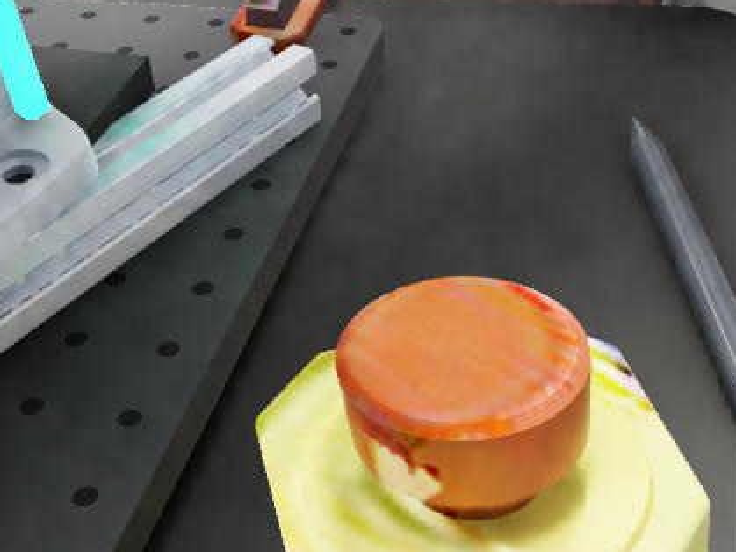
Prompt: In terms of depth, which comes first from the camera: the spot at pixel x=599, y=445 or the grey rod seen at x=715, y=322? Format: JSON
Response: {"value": "spot at pixel x=599, y=445"}

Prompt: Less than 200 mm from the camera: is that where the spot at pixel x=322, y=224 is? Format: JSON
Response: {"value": false}

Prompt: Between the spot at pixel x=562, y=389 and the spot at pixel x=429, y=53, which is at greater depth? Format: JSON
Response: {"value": "spot at pixel x=429, y=53"}

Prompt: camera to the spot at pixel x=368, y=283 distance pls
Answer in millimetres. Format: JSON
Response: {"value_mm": 373}

